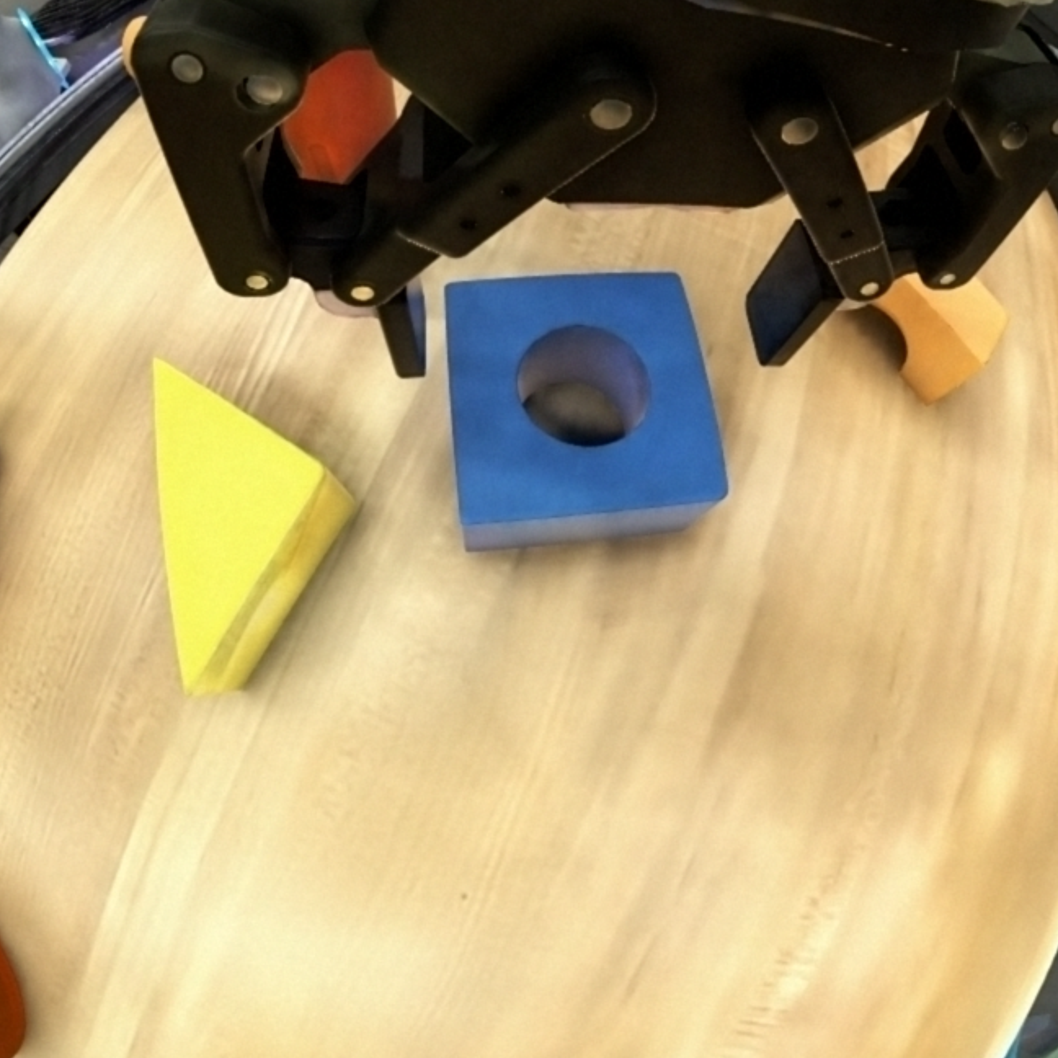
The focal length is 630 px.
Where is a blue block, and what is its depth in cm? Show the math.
Location: (603, 338)
Endpoints: (574, 274), (596, 540)
Size in pixels = √((596 − 574)² + (540 − 274)²) = 267 px
Real size ≈ 8.1 cm
Distance = focal length × real size / size in pixels = 630 × 8.1 / 267 = 19.1 cm
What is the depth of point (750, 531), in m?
0.199
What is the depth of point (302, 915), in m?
0.155
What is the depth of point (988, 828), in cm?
15.8
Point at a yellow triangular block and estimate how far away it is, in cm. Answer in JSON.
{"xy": [268, 536], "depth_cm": 15.7}
